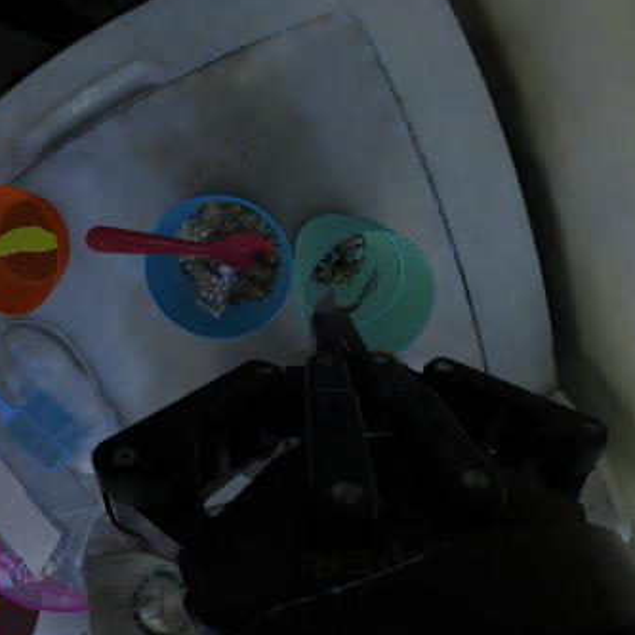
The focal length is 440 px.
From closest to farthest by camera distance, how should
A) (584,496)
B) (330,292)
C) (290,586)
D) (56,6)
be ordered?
1. (290,586)
2. (330,292)
3. (584,496)
4. (56,6)

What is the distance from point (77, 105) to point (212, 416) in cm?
36.7

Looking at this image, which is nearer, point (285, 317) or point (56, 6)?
point (285, 317)

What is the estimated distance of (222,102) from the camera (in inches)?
13.23

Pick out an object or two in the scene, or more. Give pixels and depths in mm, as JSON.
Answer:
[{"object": "plastic bag", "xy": [27, 500], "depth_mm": 293}, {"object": "blue bowl", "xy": [237, 319], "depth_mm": 381}, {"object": "red utensil", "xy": [105, 239], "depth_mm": 296}]

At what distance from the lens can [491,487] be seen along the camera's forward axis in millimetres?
75

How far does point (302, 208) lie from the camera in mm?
376

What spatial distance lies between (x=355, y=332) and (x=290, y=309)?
0.259 m

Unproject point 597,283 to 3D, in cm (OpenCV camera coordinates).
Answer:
(30.5, -3.1, 41.3)

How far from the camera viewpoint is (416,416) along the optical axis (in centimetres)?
9.6

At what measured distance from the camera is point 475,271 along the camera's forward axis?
0.428 m

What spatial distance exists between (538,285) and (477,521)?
43.5cm

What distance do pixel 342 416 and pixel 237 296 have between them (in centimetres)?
30.2

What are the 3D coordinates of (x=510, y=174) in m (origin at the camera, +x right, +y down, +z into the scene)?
(0.195, -0.137, 0.395)

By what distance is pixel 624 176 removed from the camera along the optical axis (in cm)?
30.0

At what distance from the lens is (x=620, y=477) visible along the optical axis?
479 millimetres

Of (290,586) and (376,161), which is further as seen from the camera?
(376,161)

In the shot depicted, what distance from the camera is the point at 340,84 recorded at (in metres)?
0.343
